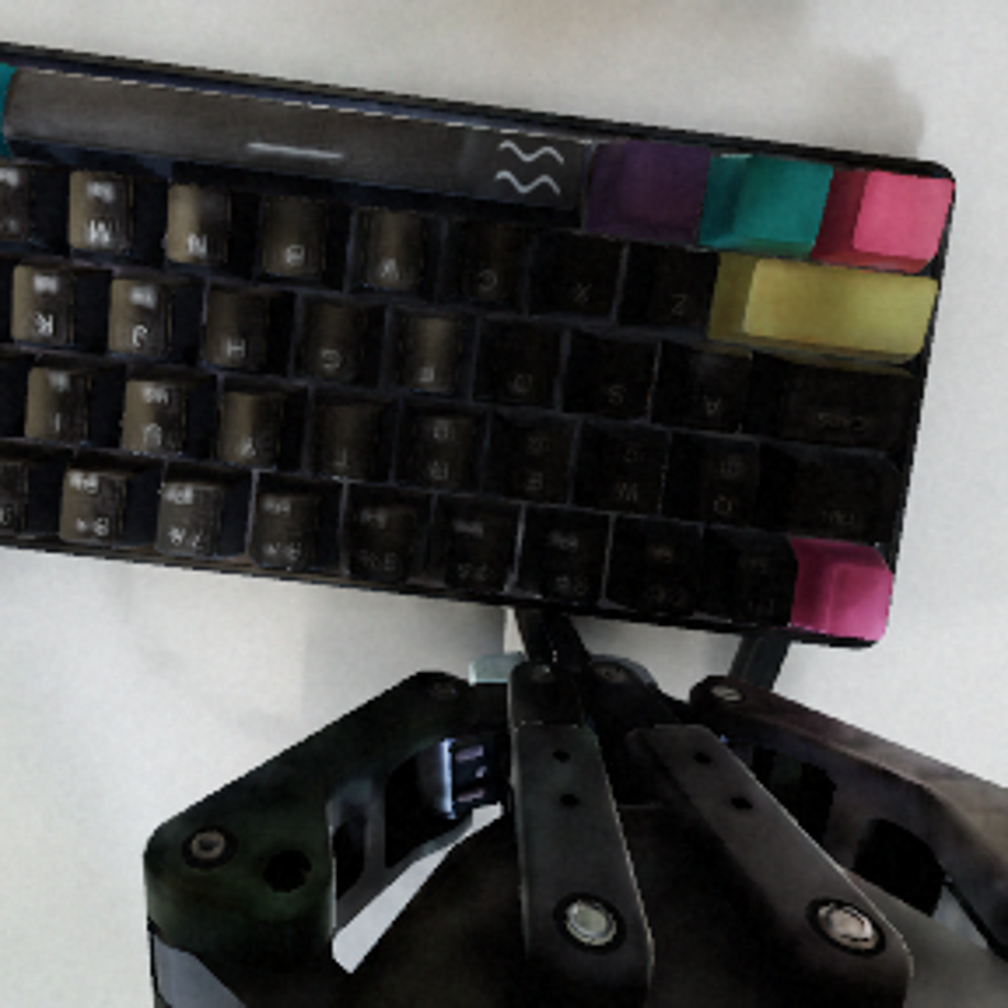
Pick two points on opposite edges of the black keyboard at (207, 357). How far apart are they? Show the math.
True size ≈ 10.3 cm
Edge pixels: (182, 569), (241, 73)
Size in the image = √((241 - 182)² + (569 - 73)²) = 499 px
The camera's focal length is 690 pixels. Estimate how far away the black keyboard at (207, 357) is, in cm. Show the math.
Distance = focal length · true size / size in the image = 690 · 10.3 / 499 = 14.2 cm
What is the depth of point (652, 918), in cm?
7.7
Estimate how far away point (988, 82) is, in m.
0.158
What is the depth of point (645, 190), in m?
0.135
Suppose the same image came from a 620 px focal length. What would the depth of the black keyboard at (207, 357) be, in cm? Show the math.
Distance = focal length · true size / size in the image = 620 · 10.3 / 499 = 12.8 cm
